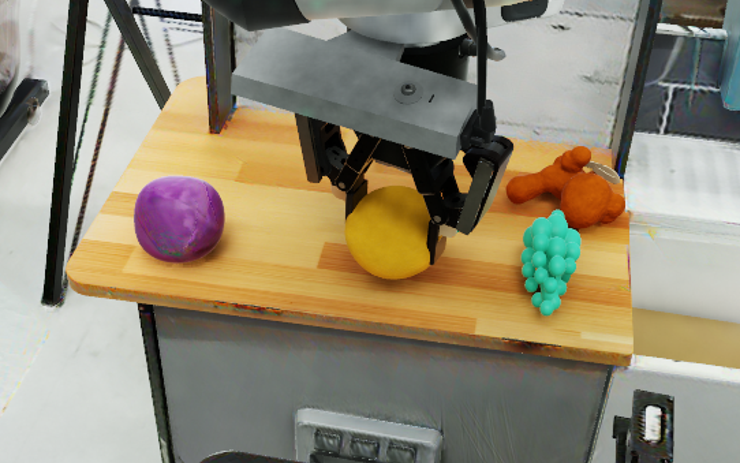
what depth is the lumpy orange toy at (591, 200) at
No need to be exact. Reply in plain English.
Judging by eye, the lumpy orange toy at (591, 200) is 0.75m from the camera.
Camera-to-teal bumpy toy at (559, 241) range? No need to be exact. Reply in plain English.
Relative to the camera, the teal bumpy toy at (559, 241) sits at a depth of 0.70m.
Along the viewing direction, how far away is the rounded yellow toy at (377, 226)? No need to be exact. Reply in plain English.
From where the picture was taken, the rounded yellow toy at (377, 226) is about 0.69m away.
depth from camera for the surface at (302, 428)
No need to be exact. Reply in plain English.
Relative to the camera, the surface at (302, 428) sits at a depth of 0.76m.
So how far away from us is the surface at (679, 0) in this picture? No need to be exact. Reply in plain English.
The estimated depth of the surface at (679, 0) from the camera is 1.92m.
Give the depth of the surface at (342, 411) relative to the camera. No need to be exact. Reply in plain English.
The surface at (342, 411) is at a depth of 0.76m.
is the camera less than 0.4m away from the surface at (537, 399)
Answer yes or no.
No
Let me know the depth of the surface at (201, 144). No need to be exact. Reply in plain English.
Looking through the camera, the surface at (201, 144) is about 0.85m away.
